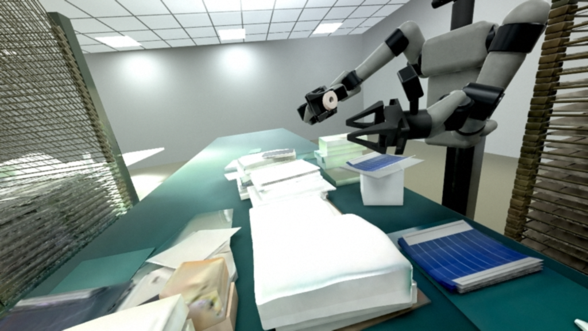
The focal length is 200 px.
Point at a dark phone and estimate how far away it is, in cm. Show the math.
Pixel: (275, 154)
Opposite edges: (261, 156), (294, 151)
Apparent span = sqrt((294 - 261)^2 + (156 - 151)^2) = 33 px
Physical span ≈ 15.3 cm
Distance from the camera = focal length * physical span / apparent span = 200 * 15.3 / 33 = 92.7 cm
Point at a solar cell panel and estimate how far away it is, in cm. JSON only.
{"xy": [484, 259], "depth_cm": 41.9}
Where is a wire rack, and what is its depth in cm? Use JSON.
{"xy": [559, 223], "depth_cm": 44.1}
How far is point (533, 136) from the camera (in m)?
0.409
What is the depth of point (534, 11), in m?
0.472
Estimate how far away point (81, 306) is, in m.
0.435
